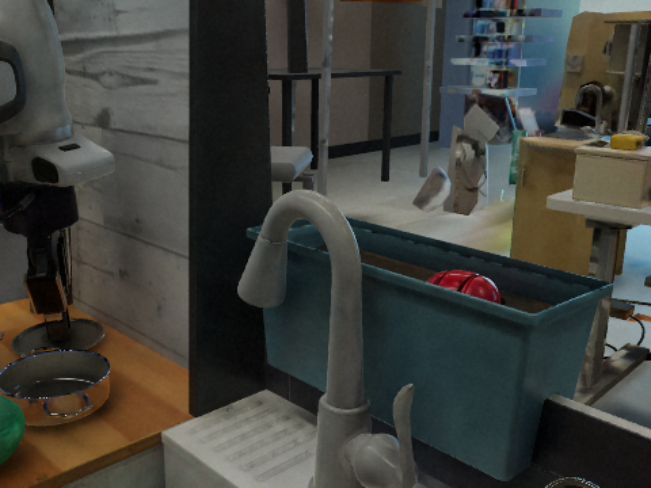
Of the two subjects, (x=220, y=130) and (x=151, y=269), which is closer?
(x=220, y=130)

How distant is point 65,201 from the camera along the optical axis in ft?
2.307

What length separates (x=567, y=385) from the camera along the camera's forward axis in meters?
0.479

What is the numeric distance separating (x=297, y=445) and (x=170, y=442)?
0.107m

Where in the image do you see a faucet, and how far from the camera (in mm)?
[263, 279], 531 mm

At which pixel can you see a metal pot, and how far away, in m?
[49, 391], 0.659 m

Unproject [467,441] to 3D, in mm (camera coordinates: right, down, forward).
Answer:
(92, 128, 468)

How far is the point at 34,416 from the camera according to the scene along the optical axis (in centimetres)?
59.0

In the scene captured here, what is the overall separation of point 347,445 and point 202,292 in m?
0.190

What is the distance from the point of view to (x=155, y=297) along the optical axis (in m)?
0.736

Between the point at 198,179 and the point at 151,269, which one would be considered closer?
the point at 198,179

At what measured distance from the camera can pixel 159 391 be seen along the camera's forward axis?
0.668m

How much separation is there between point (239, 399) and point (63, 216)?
255 millimetres

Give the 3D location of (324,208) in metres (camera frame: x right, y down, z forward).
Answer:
(-0.001, -0.024, 0.470)

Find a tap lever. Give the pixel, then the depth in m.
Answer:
[404,400], 0.455 m

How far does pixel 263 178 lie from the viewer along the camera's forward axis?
623mm

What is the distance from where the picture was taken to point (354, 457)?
477 mm

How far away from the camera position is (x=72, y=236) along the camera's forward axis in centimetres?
85.6

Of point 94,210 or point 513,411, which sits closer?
point 513,411

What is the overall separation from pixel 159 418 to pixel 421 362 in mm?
262
